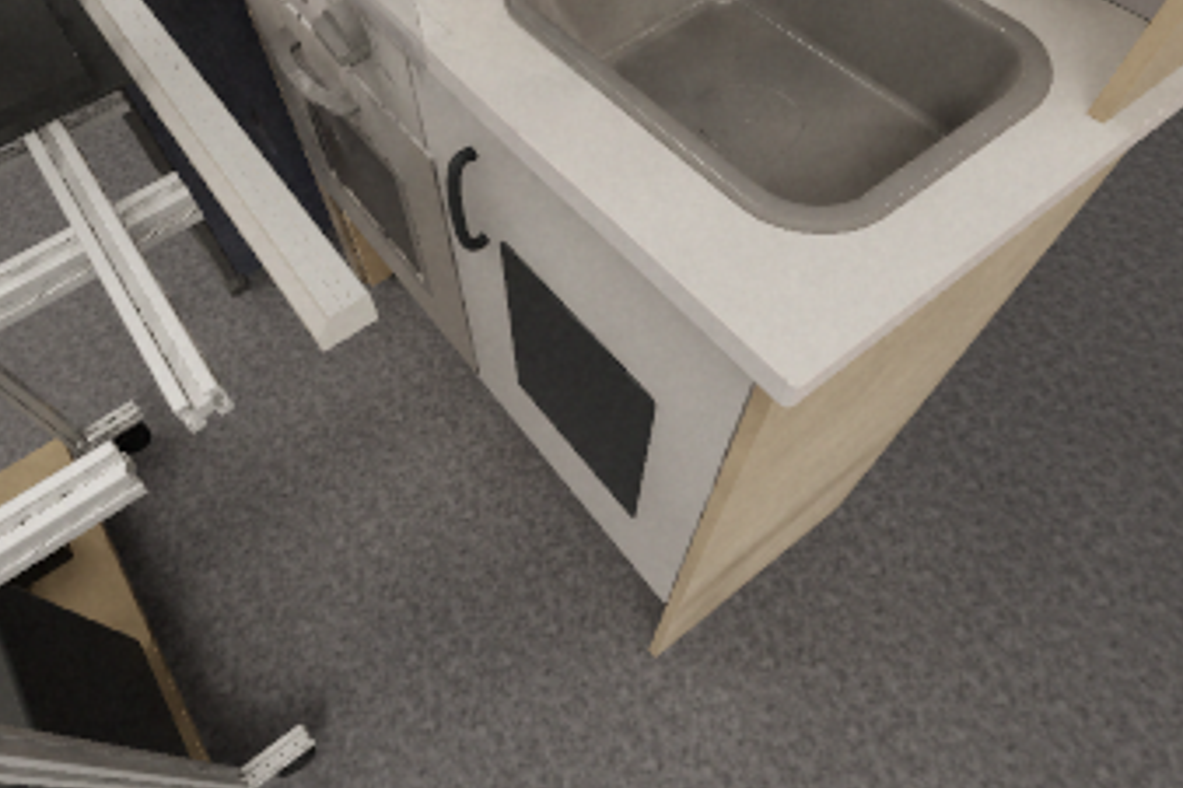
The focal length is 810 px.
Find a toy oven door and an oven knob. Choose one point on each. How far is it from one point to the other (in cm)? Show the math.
Toy oven door: at (411, 211), depth ≈ 66.9 cm
Oven knob: at (351, 43), depth ≈ 52.0 cm
Difference in the image plane ≈ 8.9 cm
Depth difference = 66.9 - 52.0 = 14.9 cm
Total distance = √(difference in the image plane² + depth difference²) = √(8.9² + 14.9²) = 17.4 cm
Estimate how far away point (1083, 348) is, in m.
1.001
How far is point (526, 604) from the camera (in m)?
0.896
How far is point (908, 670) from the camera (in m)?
0.830
